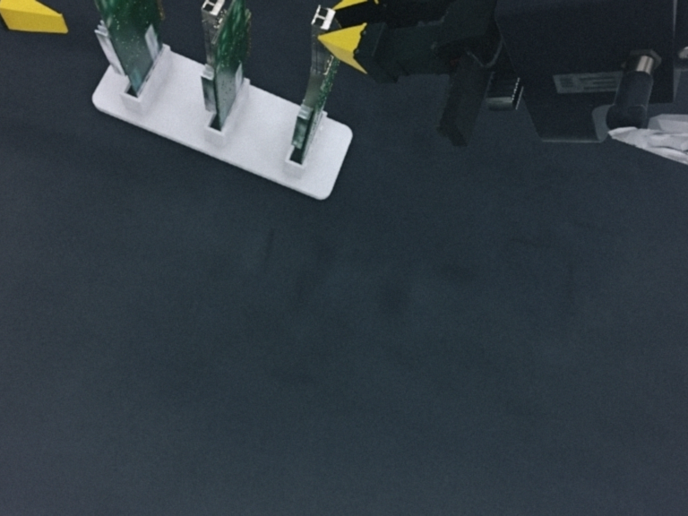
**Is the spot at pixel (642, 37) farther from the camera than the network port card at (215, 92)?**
no

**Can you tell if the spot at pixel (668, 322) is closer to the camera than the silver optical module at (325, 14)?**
no

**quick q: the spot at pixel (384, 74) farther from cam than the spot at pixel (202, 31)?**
no

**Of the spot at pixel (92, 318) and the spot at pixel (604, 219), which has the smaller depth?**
spot at pixel (92, 318)

